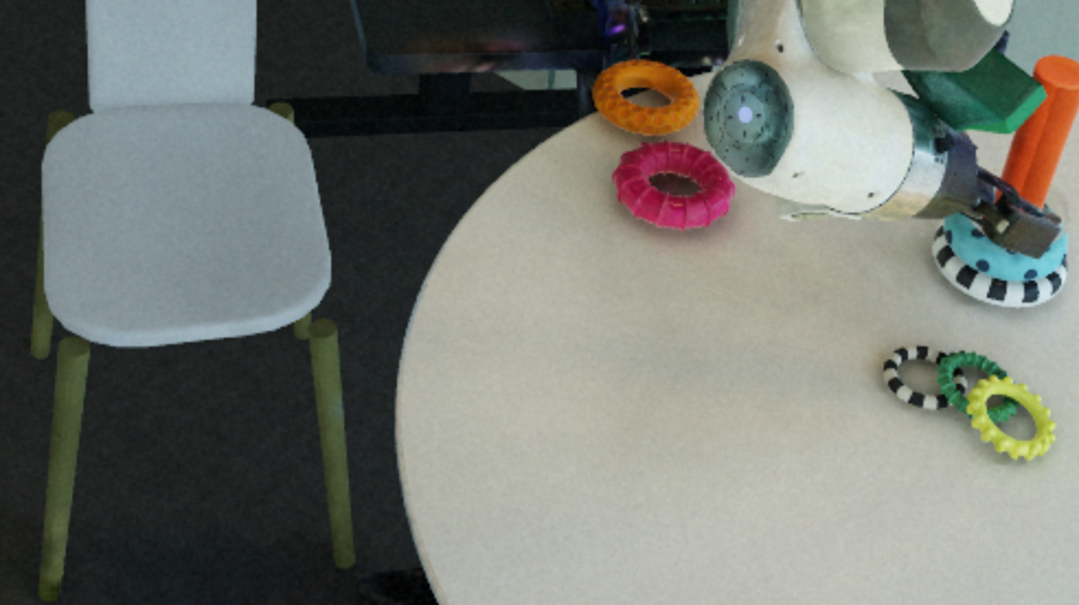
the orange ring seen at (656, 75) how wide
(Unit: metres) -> 0.09
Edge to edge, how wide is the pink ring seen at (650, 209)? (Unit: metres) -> 0.10
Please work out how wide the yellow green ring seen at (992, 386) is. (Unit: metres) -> 0.07
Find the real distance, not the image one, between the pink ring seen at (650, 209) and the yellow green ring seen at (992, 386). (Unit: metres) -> 0.29
